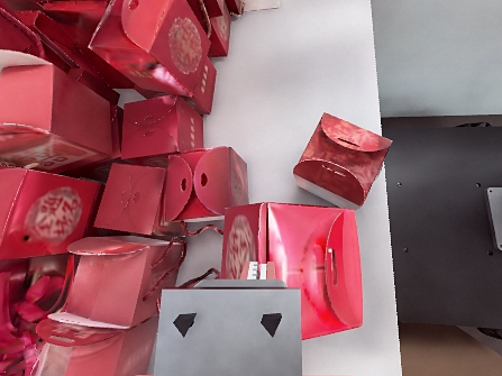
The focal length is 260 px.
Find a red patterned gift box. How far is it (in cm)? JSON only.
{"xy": [357, 161], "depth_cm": 31.6}
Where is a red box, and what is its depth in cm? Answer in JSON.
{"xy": [201, 190], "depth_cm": 31.0}
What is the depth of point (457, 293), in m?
0.69
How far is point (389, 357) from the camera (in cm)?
33.2
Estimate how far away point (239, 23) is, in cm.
50.6
